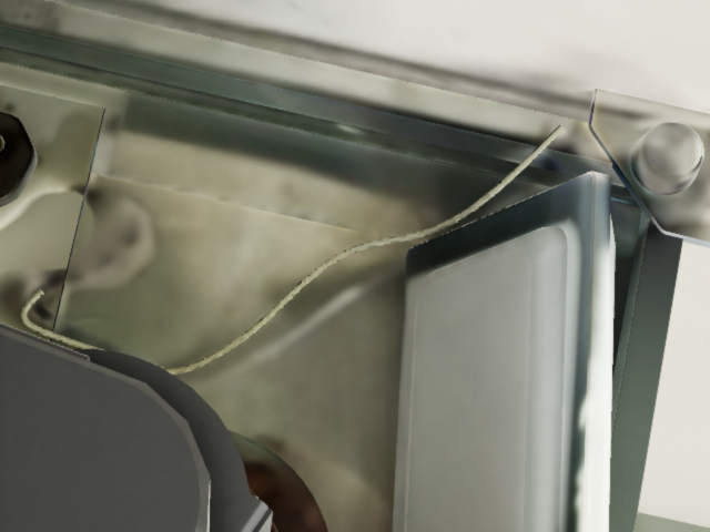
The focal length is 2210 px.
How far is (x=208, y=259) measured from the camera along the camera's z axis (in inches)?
41.93

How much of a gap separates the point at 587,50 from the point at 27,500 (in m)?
0.446

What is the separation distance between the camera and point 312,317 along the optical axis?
106.2 centimetres

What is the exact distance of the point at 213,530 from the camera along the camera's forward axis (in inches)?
24.91

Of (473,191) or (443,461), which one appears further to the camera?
(473,191)

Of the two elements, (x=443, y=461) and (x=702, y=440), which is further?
(x=702, y=440)

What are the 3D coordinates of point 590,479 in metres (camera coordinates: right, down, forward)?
(0.094, 0.085, 0.876)

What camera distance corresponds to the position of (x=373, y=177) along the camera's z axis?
108.9 cm

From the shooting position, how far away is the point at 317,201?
1.083 m

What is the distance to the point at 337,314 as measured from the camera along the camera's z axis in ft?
3.489

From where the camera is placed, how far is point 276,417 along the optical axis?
1.048 metres

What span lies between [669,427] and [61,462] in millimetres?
1064

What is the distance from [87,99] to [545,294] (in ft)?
0.951

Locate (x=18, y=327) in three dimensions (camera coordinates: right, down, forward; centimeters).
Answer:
(-15.9, 2.9, 104.4)

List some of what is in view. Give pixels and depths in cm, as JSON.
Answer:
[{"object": "grey rectangular box", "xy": [539, 286], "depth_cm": 91.3}]

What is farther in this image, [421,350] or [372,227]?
[372,227]

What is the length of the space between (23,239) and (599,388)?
31.3 centimetres

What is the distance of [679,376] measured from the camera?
1.485 m
